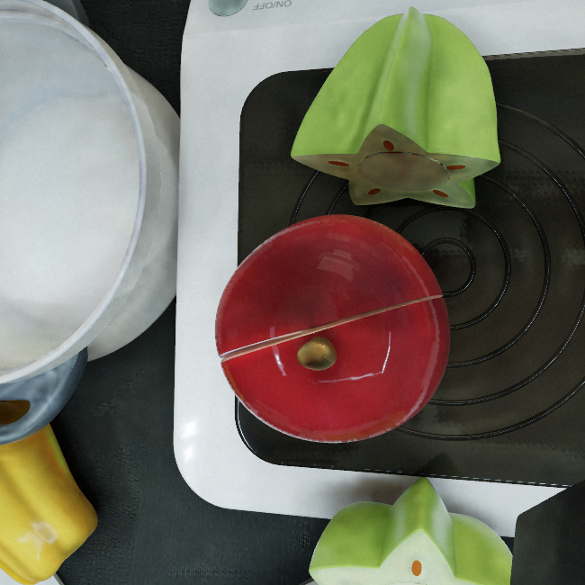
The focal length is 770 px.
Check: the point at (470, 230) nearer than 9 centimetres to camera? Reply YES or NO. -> NO
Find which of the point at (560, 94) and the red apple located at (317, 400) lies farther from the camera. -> the point at (560, 94)
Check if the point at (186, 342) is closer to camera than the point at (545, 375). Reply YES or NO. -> NO
